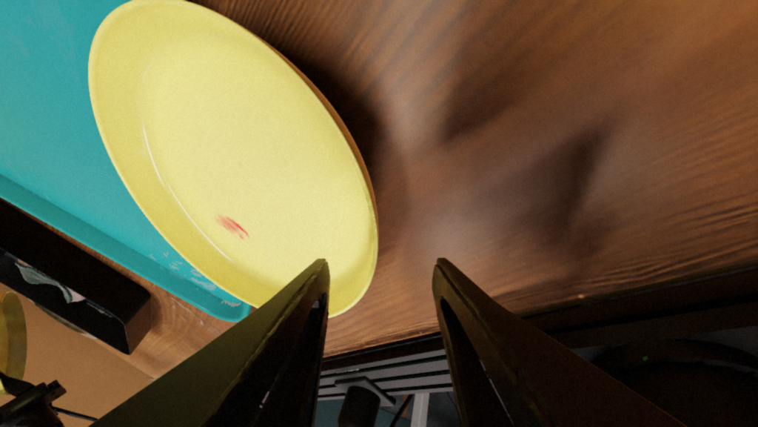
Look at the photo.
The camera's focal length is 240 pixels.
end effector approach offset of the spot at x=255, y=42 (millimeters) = 31
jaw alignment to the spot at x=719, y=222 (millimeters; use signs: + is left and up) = [-155, 10]
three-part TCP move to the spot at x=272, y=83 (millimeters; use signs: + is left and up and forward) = [50, 64, 54]
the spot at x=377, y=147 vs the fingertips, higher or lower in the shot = higher
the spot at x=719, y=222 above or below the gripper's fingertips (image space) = above
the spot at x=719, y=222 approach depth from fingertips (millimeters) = 22
